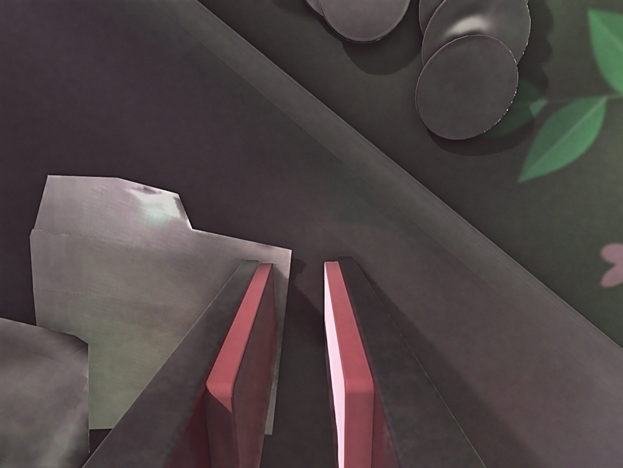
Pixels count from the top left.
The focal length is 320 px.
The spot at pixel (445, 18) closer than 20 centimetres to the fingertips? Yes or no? yes
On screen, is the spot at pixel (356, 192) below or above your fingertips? above
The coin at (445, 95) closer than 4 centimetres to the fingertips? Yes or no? no
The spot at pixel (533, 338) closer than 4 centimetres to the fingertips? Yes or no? no
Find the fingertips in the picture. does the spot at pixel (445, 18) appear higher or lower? higher
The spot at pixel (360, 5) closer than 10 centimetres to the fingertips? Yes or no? yes
